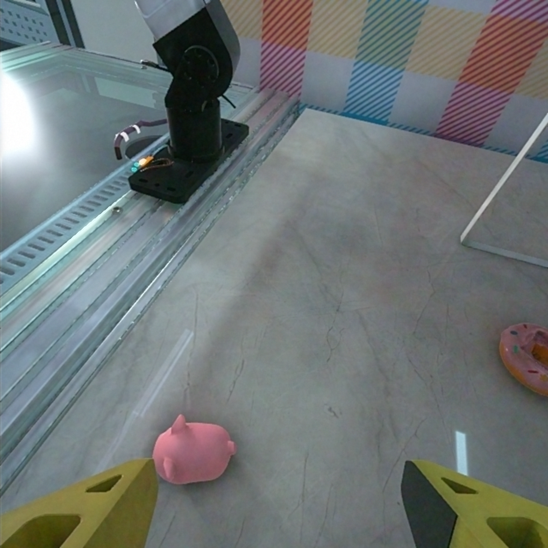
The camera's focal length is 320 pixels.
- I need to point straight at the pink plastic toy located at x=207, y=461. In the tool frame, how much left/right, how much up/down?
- 3.9 cm to the left / 7.6 cm down.
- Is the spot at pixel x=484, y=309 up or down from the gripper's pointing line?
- Down.
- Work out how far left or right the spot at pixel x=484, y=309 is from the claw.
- 19.6 cm to the right.
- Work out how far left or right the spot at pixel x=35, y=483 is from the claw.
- 14.0 cm to the left.
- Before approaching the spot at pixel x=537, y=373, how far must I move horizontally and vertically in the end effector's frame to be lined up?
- 19.4 cm to the right / 6.9 cm down.
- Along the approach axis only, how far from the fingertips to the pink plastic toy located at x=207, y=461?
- 6.6 cm.
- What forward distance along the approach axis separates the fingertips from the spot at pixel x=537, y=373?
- 13.3 cm.
